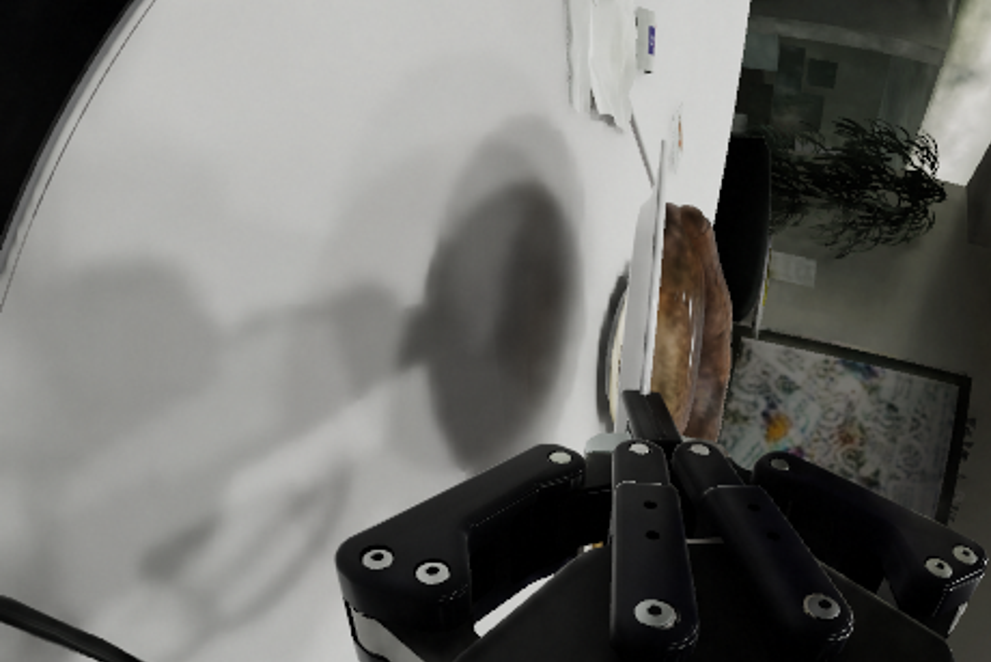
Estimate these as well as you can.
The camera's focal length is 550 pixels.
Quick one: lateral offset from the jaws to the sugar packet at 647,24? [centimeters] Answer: Right by 4.4 centimeters
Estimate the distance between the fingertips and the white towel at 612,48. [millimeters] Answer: 264 millimeters
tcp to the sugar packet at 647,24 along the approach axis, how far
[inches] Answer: 10.4 inches
